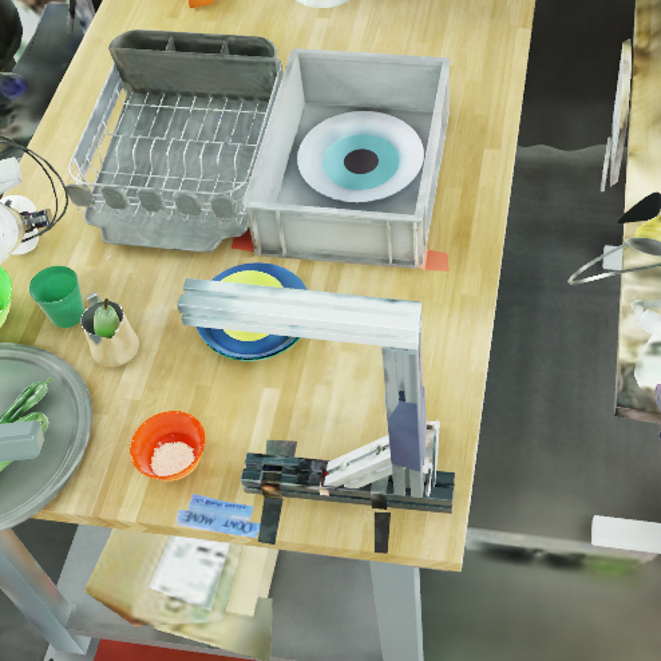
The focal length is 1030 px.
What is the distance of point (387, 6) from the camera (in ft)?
7.042

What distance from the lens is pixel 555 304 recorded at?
8.504ft

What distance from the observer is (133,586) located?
195.6cm

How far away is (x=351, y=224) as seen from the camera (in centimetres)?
168.3

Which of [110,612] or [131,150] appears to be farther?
[110,612]

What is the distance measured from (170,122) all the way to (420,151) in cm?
46.4

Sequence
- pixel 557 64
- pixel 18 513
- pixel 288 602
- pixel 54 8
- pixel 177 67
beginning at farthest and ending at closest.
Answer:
pixel 54 8
pixel 557 64
pixel 288 602
pixel 177 67
pixel 18 513

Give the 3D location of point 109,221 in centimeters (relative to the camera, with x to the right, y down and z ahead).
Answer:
(-38.3, -19.0, 182.3)

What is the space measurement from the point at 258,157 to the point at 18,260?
1.493ft

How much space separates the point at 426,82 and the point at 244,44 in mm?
340

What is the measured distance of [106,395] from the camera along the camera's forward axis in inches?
64.51

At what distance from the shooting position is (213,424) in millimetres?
1590

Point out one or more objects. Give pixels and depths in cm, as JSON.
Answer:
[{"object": "grey dish rack", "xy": [103, 109], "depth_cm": 189.3}, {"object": "red-orange bowl", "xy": [173, 426], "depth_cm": 156.3}, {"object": "dark green cup", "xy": [54, 297], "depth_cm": 173.1}, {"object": "plate", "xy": [355, 169], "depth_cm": 186.6}, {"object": "utensil holder", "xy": [183, 74], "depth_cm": 190.2}]

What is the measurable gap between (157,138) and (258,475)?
722 millimetres

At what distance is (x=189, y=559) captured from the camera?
1978 mm

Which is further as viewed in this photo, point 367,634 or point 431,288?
point 367,634

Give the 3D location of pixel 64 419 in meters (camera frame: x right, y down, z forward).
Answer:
(-0.404, 0.135, 1.617)

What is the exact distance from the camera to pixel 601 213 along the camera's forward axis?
2754mm
